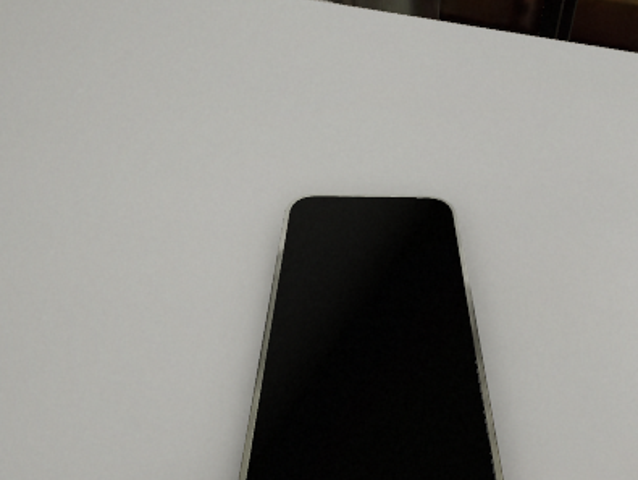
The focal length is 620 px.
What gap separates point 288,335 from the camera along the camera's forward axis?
0.216 meters

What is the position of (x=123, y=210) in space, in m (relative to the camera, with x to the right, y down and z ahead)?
(-0.088, -0.014, 0.286)

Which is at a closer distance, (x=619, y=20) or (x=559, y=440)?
(x=559, y=440)

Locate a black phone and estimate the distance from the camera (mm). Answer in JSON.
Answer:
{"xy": [402, 419], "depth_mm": 190}

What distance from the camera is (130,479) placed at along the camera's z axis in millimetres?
191

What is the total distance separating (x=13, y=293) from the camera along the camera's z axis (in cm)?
25.0

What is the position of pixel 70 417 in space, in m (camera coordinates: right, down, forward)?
(-0.079, 0.056, 0.208)

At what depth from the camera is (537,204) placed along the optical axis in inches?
10.95

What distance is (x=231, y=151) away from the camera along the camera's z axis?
31.9cm

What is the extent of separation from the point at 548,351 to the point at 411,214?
79 millimetres

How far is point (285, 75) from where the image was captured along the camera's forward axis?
1.250ft

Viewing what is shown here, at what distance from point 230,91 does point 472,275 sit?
0.196 metres

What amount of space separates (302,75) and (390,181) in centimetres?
12.2

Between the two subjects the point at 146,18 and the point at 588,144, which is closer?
the point at 588,144

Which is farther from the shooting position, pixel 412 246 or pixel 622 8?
pixel 622 8

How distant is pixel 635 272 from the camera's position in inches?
9.60

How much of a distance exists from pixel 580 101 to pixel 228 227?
21.9 centimetres

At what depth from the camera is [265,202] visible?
0.286m
